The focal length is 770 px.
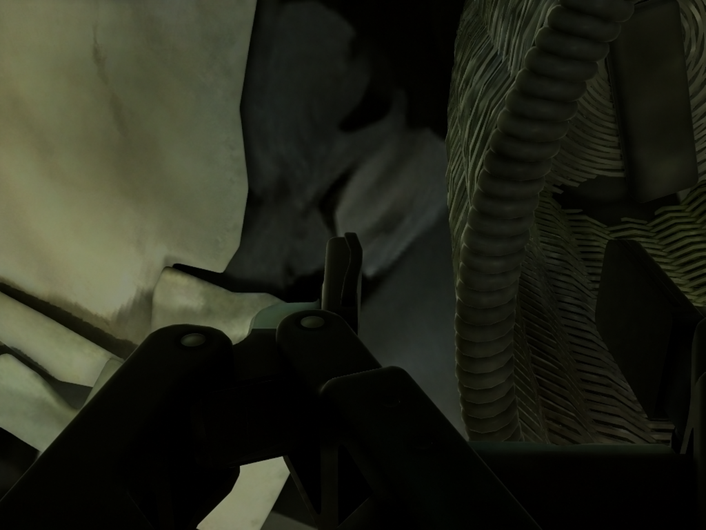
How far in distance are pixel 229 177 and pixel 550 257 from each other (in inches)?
6.33

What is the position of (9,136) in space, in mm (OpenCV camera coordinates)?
(-156, -58, 348)

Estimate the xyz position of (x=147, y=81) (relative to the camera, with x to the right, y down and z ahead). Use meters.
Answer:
(-0.092, -0.082, 0.342)

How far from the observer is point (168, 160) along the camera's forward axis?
36.1 cm

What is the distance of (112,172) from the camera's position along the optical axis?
0.36 meters

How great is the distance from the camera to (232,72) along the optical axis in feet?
1.15

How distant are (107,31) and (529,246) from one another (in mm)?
210

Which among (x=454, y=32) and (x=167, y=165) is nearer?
(x=167, y=165)

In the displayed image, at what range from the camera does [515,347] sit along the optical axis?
0.26 meters

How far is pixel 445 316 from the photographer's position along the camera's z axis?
41.7 cm

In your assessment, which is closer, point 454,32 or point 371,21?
point 371,21

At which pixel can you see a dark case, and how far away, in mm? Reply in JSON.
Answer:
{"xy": [660, 82], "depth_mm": 385}

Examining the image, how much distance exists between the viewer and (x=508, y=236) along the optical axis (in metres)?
0.14

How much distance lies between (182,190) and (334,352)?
270mm

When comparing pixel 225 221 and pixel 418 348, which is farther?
pixel 418 348

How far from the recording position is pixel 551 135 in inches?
5.37

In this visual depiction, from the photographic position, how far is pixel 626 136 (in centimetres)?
39.9

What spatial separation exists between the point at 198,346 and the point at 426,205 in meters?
0.31
